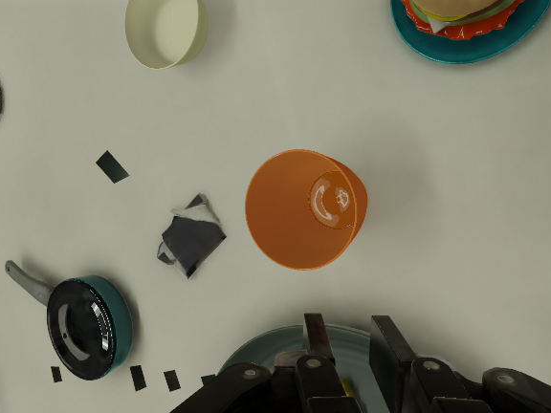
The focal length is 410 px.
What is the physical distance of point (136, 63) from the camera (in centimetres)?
41.3

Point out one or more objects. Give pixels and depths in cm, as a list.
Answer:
- orange cup [320, 212]: 33.8 cm
- cookware [78, 305]: 43.9 cm
- dark cloth scrap [179, 240]: 40.5 cm
- toy tomato slice [499, 21]: 25.2 cm

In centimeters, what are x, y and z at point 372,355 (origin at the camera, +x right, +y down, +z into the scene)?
(3.8, 5.8, 16.0)

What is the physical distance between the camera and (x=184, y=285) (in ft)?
1.361

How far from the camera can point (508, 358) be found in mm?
288

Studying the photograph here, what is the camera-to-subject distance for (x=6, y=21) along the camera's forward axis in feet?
1.639

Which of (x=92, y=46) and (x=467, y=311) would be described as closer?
(x=467, y=311)

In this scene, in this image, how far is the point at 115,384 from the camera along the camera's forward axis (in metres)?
0.478

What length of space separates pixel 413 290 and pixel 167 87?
11.40 inches

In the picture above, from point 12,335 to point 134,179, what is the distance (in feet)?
1.066

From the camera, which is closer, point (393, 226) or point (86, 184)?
point (393, 226)

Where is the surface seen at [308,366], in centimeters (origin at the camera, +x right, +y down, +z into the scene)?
(0.9, 4.6, 11.7)

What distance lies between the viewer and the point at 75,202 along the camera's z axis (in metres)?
0.477

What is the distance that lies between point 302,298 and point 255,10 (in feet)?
0.822

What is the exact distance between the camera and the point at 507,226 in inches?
11.03

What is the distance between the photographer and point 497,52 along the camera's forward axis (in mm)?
265

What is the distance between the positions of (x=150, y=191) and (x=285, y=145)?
0.160 meters

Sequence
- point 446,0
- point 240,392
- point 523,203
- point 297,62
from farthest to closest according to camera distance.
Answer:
1. point 297,62
2. point 523,203
3. point 446,0
4. point 240,392
